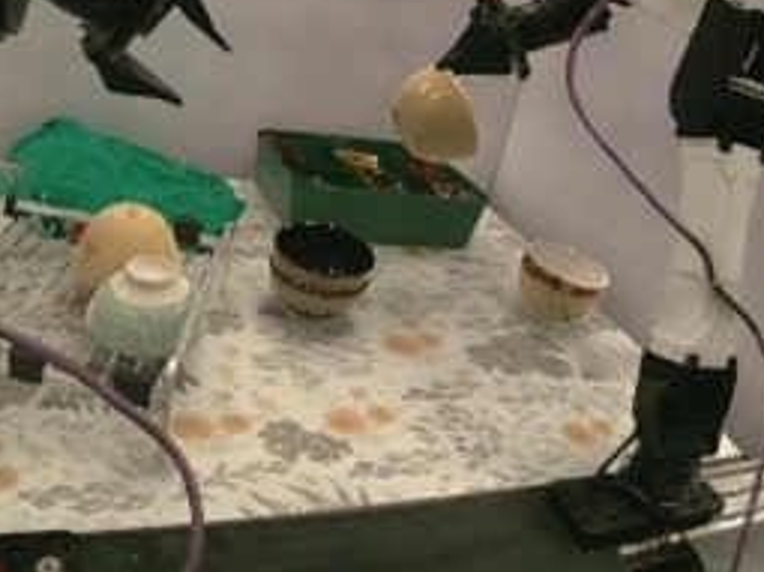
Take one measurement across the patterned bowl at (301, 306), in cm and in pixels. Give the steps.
Real span ≈ 9.0 cm
Opposite edges: (273, 286), (355, 304)
Apparent span = √((355 − 273)² + (304 − 286)²) = 84 px
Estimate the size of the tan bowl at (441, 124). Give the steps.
Real span ≈ 10.3 cm
Opposite edges: (413, 78), (455, 161)
Apparent span = √((455 − 413)² + (161 − 78)²) = 93 px
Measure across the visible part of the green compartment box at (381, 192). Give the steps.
Real span ≈ 34.0 cm
Opposite edges: (255, 178), (484, 204)
Apparent span = √((484 − 255)² + (204 − 178)²) = 230 px
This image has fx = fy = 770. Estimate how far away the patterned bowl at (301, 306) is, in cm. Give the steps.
Depth = focal length × real span ÷ apparent span = 770 × 9.0 ÷ 84 = 82.5 cm
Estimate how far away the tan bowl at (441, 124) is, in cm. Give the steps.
Depth = focal length × real span ÷ apparent span = 770 × 10.3 ÷ 93 = 85.3 cm
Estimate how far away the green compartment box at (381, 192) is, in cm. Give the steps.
Depth = focal length × real span ÷ apparent span = 770 × 34.0 ÷ 230 = 113.8 cm
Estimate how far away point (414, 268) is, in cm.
104.3
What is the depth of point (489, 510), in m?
0.671
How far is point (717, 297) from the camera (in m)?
0.599
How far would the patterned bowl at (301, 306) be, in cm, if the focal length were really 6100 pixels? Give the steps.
Depth = focal length × real span ÷ apparent span = 6100 × 9.0 ÷ 84 = 653.6 cm
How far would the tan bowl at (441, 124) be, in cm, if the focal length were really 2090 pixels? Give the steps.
Depth = focal length × real span ÷ apparent span = 2090 × 10.3 ÷ 93 = 231.5 cm
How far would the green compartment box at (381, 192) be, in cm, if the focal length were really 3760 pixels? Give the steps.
Depth = focal length × real span ÷ apparent span = 3760 × 34.0 ÷ 230 = 555.8 cm
